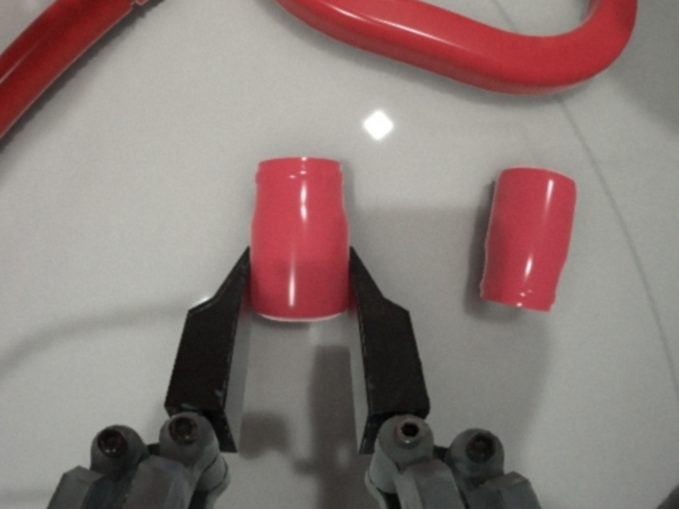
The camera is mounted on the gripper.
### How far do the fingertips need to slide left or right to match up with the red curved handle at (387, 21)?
Right: 0.027 m.

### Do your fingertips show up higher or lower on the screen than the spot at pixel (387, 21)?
Lower.

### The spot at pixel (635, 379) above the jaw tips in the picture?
No.

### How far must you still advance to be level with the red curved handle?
Approx. 0.035 m.

